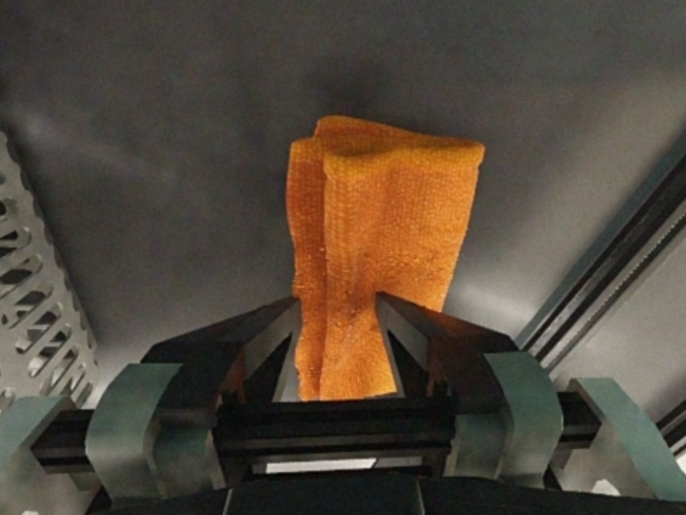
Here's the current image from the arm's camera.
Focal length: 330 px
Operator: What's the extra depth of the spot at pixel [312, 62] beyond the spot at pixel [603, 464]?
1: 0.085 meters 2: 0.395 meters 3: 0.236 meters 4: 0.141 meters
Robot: 1: 0.085 meters
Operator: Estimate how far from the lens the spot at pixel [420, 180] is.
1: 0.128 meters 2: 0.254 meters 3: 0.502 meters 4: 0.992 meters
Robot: 1: 0.128 meters
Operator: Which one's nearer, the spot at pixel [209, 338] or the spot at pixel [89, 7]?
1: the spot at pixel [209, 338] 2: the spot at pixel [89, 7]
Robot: 1: the spot at pixel [209, 338]
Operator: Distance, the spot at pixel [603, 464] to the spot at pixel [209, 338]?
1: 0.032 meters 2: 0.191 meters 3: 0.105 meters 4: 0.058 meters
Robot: 3: 0.105 meters
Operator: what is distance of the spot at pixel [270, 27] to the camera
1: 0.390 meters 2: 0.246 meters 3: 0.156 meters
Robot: 3: 0.156 meters
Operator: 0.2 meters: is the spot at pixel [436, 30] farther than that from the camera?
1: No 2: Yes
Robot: 1: No
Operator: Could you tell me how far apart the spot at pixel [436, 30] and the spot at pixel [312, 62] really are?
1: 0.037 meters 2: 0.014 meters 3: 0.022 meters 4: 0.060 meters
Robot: 4: 0.060 meters
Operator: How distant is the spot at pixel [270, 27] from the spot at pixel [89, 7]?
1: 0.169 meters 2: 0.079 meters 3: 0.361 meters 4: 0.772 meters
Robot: 2: 0.079 meters
